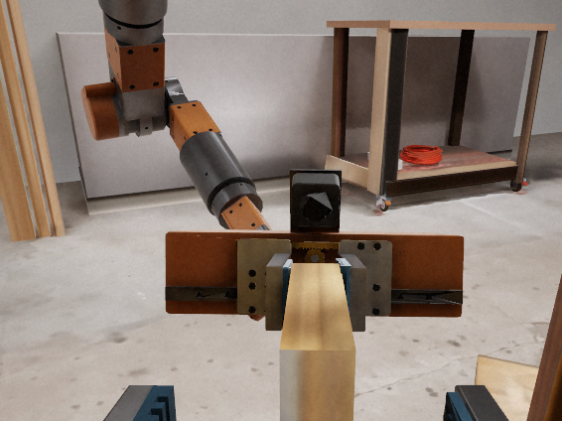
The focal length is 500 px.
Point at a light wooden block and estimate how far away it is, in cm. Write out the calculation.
Location: (309, 368)
Opposite edges: (280, 371), (355, 371)
Apparent span = 355 - 280 = 75 px
True span: about 1.8 cm
Depth = focal length * true span / apparent span = 500 * 1.8 / 75 = 12.0 cm
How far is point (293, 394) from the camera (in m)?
0.124
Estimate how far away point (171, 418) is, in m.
0.097
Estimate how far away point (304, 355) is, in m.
0.121
